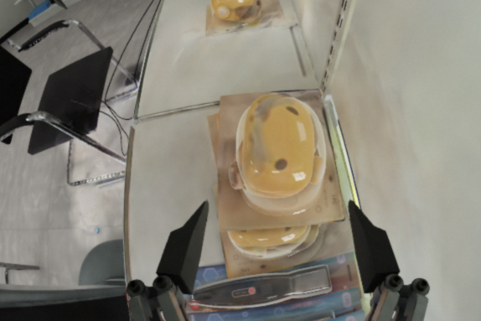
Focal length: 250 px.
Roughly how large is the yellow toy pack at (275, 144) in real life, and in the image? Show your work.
True size ~ 12.5 cm
Edge pixels: (272, 91), (281, 227)
Apparent size = sqrt((281 - 272)**2 + (227 - 91)**2) = 136 px
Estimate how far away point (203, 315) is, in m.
0.257
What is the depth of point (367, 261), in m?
0.111
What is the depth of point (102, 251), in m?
0.739
